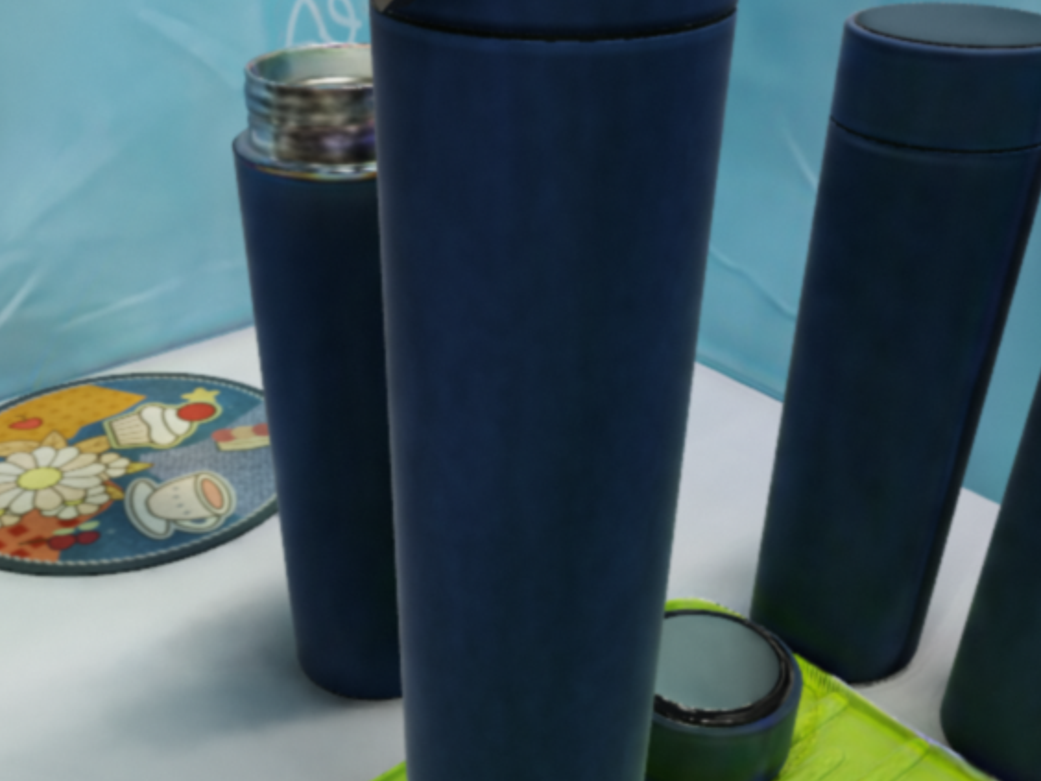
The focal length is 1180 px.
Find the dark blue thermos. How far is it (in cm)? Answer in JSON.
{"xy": [550, 152], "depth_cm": 18.9}
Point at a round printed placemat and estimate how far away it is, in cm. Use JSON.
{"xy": [181, 453], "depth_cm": 56.2}
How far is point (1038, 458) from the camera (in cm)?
33.9
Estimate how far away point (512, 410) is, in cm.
21.7
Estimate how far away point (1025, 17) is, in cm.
33.5
